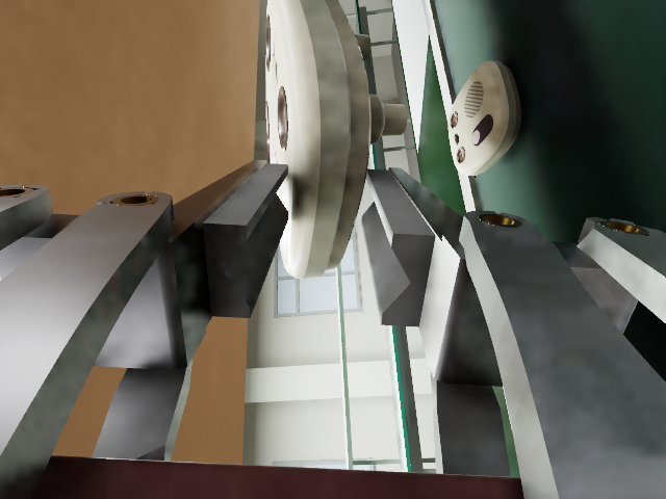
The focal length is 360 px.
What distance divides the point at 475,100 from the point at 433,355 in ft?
1.30

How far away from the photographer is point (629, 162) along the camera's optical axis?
0.716ft

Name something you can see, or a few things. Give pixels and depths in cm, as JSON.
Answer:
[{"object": "cream rounded-square casing", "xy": [315, 104], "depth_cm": 9.7}]

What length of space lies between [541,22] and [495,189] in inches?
7.08

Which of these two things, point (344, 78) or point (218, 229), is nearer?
point (218, 229)

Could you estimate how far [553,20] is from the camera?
28.4 cm

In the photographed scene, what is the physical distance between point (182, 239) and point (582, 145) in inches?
11.91

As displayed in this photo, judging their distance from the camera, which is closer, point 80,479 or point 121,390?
point 80,479

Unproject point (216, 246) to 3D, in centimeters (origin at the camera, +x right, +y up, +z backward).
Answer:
(-2.1, 0.0, -6.3)

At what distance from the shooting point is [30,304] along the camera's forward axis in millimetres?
26

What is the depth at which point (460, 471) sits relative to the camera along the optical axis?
0.04m

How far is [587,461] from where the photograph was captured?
0.056ft

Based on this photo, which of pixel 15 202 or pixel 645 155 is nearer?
pixel 15 202

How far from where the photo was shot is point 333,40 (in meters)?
0.10

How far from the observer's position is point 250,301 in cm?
6.9

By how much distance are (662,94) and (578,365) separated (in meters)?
0.25

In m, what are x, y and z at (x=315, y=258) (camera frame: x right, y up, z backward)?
(-0.007, -0.003, -0.137)

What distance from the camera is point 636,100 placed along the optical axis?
0.684 ft
